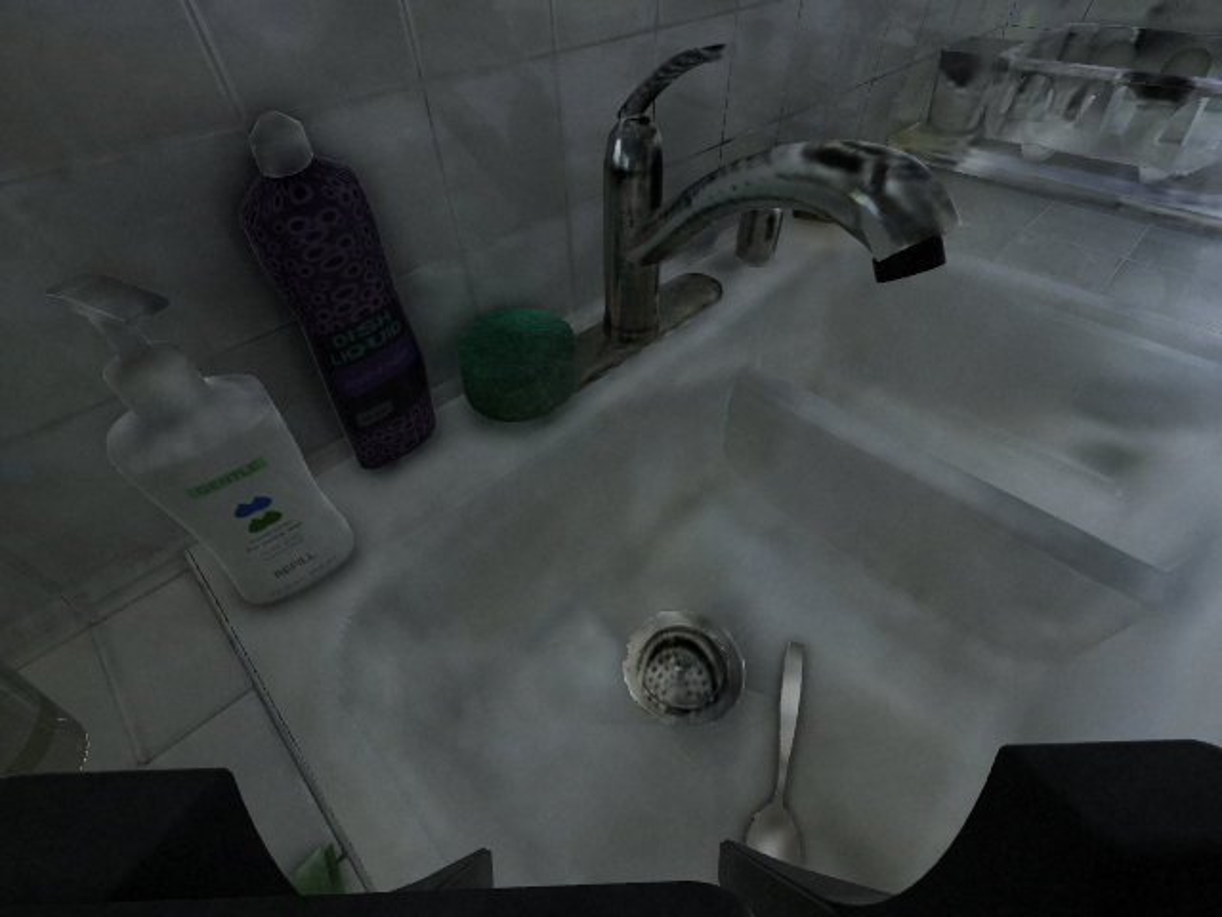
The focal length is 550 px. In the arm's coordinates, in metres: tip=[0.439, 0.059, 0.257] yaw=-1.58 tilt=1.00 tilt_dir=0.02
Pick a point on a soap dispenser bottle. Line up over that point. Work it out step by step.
Soap dispenser bottle: pixel (264, 493)
Spot straight below the gripper: below the image
Offset right in the image ~ -0.187 m
Offset up in the image ~ 0.180 m
Image right, in the arm's axes = (cos(yaw), sin(yaw)) = (cos(-1.58), sin(-1.58)) = (-0.009, -1.000)
Image up, in the arm's axes = (-sin(yaw), cos(yaw)) = (1.000, -0.009)
Move = offset right * image right + offset up * image up = -0.187 * (-0.009, -1.000) + 0.180 * (1.000, -0.009) = (0.182, 0.185) m
Goal = tip + move = (0.439, 0.059) + (0.182, 0.185) = (0.621, 0.244) m
Distance to move = sqrt(0.182**2 + 0.185**2) = 0.260 m
Lined up to begin with (within 0.02 m)? 0.260 >= 0.02, so no
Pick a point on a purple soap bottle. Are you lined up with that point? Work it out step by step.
Purple soap bottle: pixel (377, 384)
Spot straight below the gripper: below the image
Offset right in the image ~ -0.156 m
Offset up in the image ~ 0.288 m
Image right, in the arm's axes = (cos(yaw), sin(yaw)) = (cos(-1.58), sin(-1.58)) = (-0.009, -1.000)
Image up, in the arm's axes = (-sin(yaw), cos(yaw)) = (1.000, -0.009)
Move = offset right * image right + offset up * image up = -0.156 * (-0.009, -1.000) + 0.288 * (1.000, -0.009) = (0.289, 0.153) m
Goal = tip + move = (0.439, 0.059) + (0.289, 0.153) = (0.728, 0.212) m
Distance to move = sqrt(0.289**2 + 0.153**2) = 0.327 m
Lined up (within 0.02 m)? 0.327 >= 0.02, so no
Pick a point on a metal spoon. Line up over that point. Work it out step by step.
Metal spoon: pixel (776, 835)
Spot straight below the gripper: below the image
Offset right in the image ~ 0.124 m
Offset up in the image ~ 0.054 m
Image right, in the arm's axes = (cos(yaw), sin(yaw)) = (cos(-1.58), sin(-1.58)) = (-0.009, -1.000)
Image up, in the arm's axes = (-sin(yaw), cos(yaw)) = (1.000, -0.009)
Move = offset right * image right + offset up * image up = 0.124 * (-0.009, -1.000) + 0.054 * (1.000, -0.009) = (0.053, -0.124) m
Goal = tip + move = (0.439, 0.059) + (0.053, -0.124) = (0.492, -0.065) m
Distance to move = sqrt(0.053**2 + (-0.124)**2) = 0.135 m
Lined up to begin with (within 0.02 m)? 0.135 >= 0.02, so no
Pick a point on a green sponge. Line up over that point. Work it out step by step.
Green sponge: pixel (541, 360)
Spot straight below the gripper: below the image
Offset right in the image ~ -0.045 m
Offset up in the image ~ 0.335 m
Image right, in the arm's axes = (cos(yaw), sin(yaw)) = (cos(-1.58), sin(-1.58)) = (-0.009, -1.000)
Image up, in the arm's axes = (-sin(yaw), cos(yaw)) = (1.000, -0.009)
Move = offset right * image right + offset up * image up = -0.045 * (-0.009, -1.000) + 0.335 * (1.000, -0.009) = (0.335, 0.042) m
Goal = tip + move = (0.439, 0.059) + (0.335, 0.042) = (0.774, 0.101) m
Distance to move = sqrt(0.335**2 + 0.042**2) = 0.338 m
Lined up to begin with (within 0.02 m)? 0.338 >= 0.02, so no
